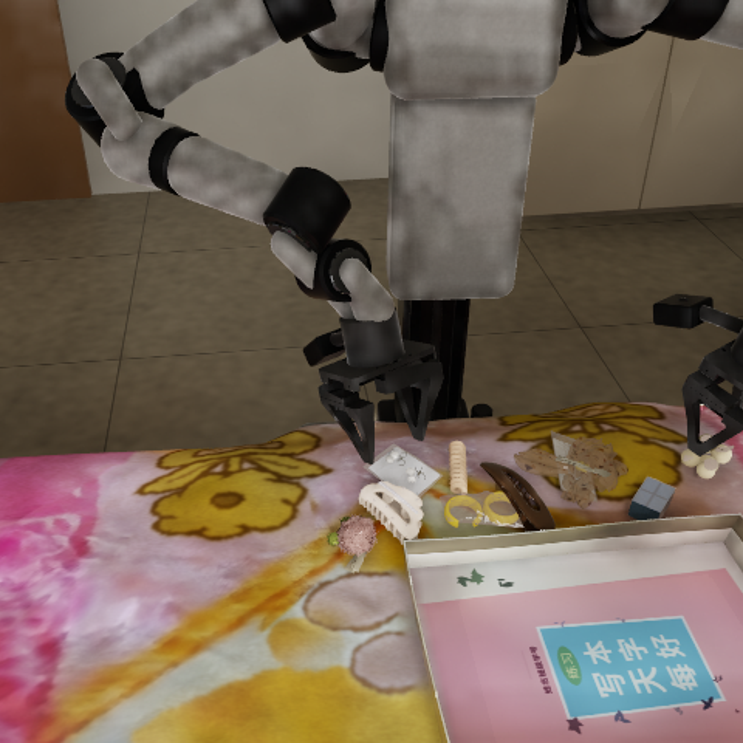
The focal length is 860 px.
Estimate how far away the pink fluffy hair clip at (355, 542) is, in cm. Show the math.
Physical size ≈ 3.5 cm
Edge pixels: (337, 531), (369, 551)
Size in the image = √((369 - 337)² + (551 - 531)²) = 38 px
Depth = focal length × physical size / size in the image = 860 × 3.5 / 38 = 79.2 cm
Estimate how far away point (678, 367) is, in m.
2.109
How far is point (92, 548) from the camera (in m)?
0.828
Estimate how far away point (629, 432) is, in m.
0.938
